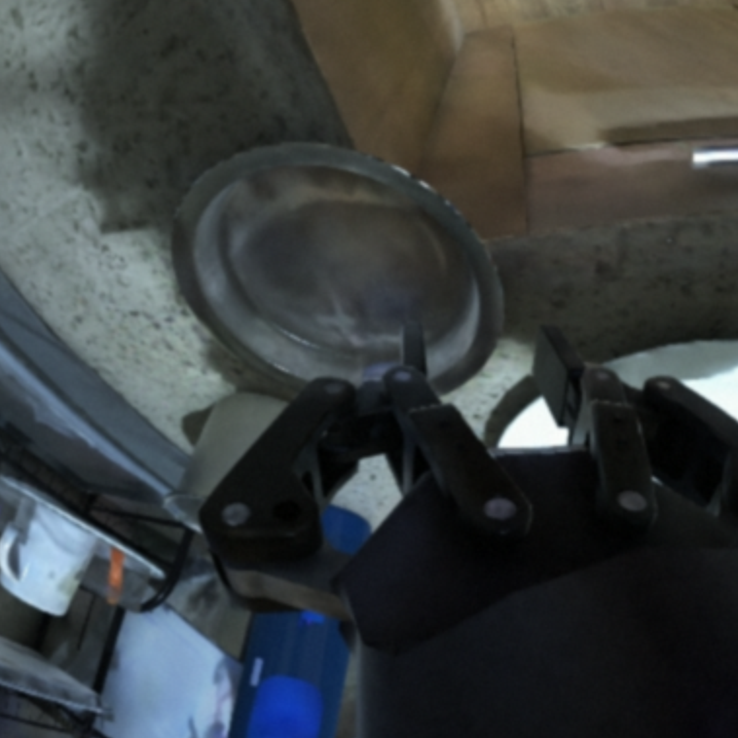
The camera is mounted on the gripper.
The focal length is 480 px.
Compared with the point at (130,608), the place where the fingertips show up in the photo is higher.
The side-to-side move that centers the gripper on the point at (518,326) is 0.026 m to the right.
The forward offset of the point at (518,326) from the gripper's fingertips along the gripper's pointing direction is 0.037 m.
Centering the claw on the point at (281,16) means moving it 0.068 m to the left and 0.122 m up.
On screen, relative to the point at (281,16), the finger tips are lower.
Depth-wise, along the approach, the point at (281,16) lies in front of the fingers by 0.012 m.
